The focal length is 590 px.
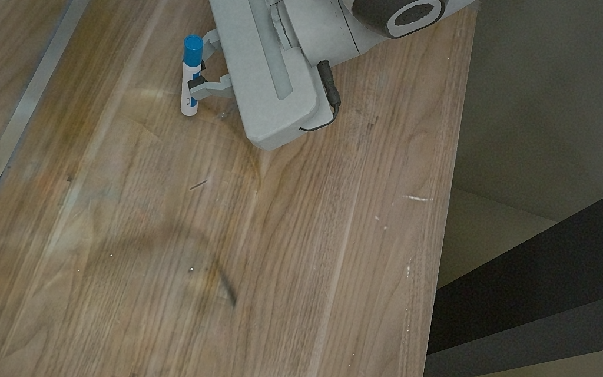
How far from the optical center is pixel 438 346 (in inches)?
45.49

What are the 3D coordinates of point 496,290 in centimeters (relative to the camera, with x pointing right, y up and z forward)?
(32.9, -17.2, 98.9)

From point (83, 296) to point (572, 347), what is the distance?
74.6cm

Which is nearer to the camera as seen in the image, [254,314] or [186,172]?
[254,314]

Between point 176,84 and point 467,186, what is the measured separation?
1.201 m

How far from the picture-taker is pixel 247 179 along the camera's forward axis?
63.8cm

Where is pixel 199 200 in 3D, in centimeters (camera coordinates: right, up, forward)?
(-10.7, -1.3, 61.7)

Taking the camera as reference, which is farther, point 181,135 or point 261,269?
point 181,135

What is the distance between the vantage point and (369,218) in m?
0.650

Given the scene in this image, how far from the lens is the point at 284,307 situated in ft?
1.942

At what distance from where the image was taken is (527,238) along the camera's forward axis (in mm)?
1698

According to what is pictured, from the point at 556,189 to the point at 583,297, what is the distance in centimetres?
90.8

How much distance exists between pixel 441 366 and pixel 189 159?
0.857 m

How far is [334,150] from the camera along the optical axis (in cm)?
67.4

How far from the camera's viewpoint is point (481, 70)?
4.118ft

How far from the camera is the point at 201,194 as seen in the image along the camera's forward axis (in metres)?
0.620

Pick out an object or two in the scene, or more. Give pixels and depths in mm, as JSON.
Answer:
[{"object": "marker", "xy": [193, 72], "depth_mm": 565}]

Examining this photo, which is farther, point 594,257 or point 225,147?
point 594,257
